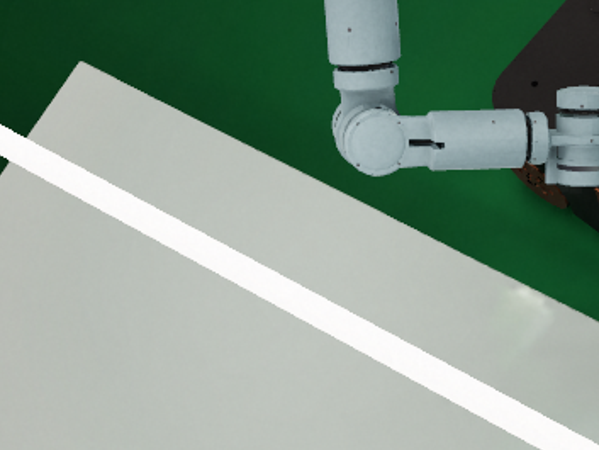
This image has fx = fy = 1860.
Depth of pixel 523,279 from the viewer?
A. 0.57 m
B. 1.01 m
C. 1.81 m
D. 3.24 m
Answer: D.
the camera and pixel 577,199 more than 5 m apart?
A. No
B. Yes
Answer: A.
what is distance of pixel 335,33 to the camera
A. 0.52 m
B. 1.05 m
C. 2.09 m
Answer: C.
